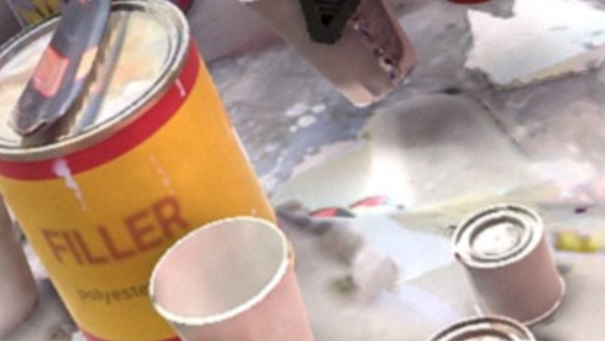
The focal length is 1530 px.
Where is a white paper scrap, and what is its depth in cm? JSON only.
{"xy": [575, 31], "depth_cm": 114.5}
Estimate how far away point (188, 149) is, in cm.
96.0
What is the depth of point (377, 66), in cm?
106.9
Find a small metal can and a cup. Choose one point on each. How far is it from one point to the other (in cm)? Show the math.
Small metal can: at (497, 270), depth ≈ 90.9 cm
Cup: at (229, 266), depth ≈ 95.7 cm
Difference in the image plane ≈ 15.6 cm
Depth difference = 95.7 − 90.9 = 4.8 cm
Total distance = √(difference in the image plane² + depth difference²) = √(15.6² + 4.8²) = 16.3 cm
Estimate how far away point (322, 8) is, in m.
1.042
